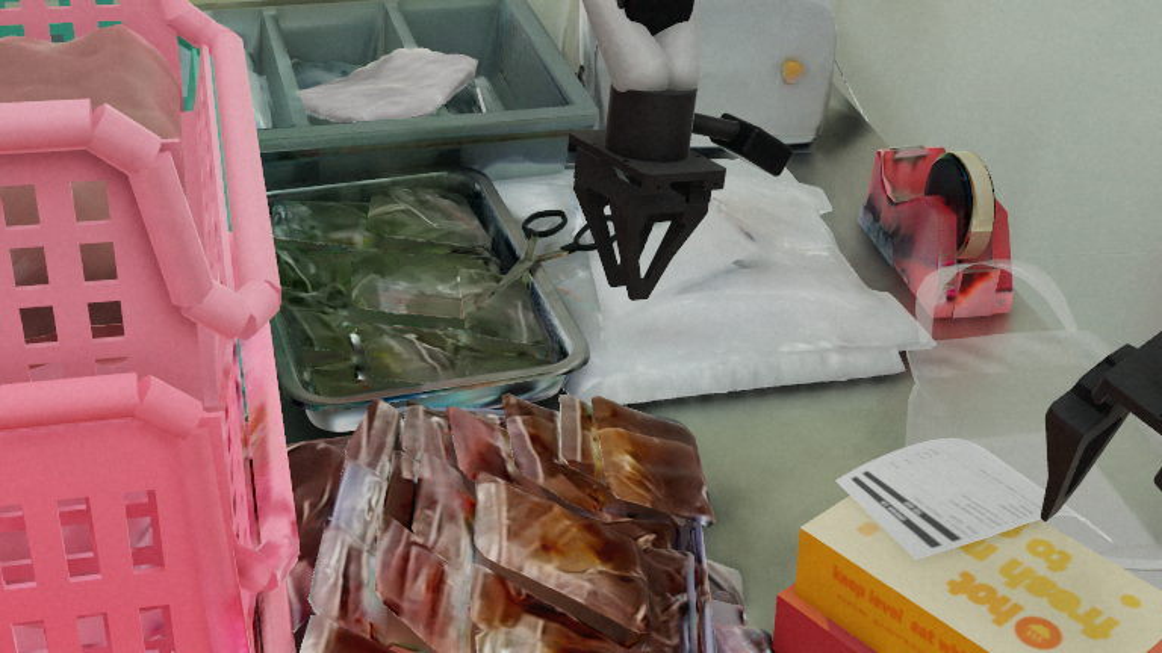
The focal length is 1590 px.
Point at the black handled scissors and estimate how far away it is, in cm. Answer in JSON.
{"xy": [531, 238], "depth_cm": 122.9}
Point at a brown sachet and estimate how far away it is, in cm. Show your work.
Pixel: (571, 540)
Edges: (475, 506), (648, 593)
Apparent span = sqrt((648 - 475)**2 + (593 - 506)**2) = 194 px
Actual span ~ 11.6 cm
Distance from the camera = focal length * actual span / apparent span = 1590 * 11.6 / 194 = 95.1 cm
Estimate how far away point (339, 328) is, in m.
1.164
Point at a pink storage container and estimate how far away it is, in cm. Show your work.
Pixel: (158, 442)
Edges: (23, 512), (229, 512)
Apparent span = 229 - 23 = 206 px
Actual span ~ 7.9 cm
Distance from the camera = focal length * actual span / apparent span = 1590 * 7.9 / 206 = 61.0 cm
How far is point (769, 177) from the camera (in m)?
1.401
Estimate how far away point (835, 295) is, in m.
1.218
